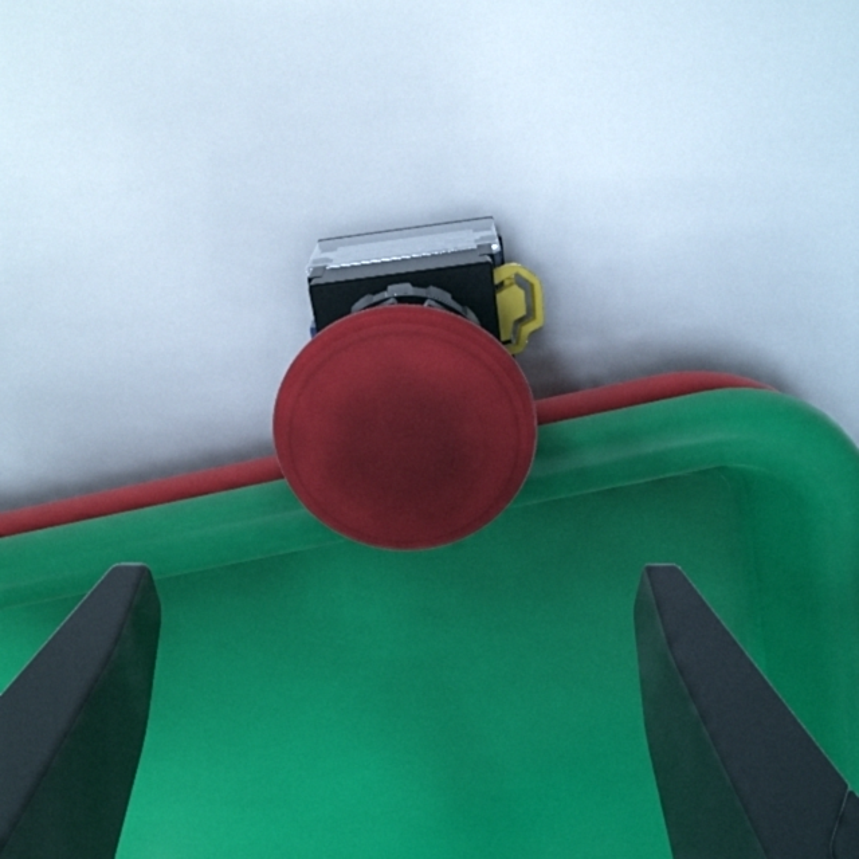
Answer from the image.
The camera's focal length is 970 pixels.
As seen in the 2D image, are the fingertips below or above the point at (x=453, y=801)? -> above
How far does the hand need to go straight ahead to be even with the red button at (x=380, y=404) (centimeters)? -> 2.3
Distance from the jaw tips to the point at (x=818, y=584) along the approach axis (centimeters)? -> 3.6
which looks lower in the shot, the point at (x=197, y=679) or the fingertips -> the point at (x=197, y=679)
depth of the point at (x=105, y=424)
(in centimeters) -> 21.7
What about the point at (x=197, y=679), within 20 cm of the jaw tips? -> yes
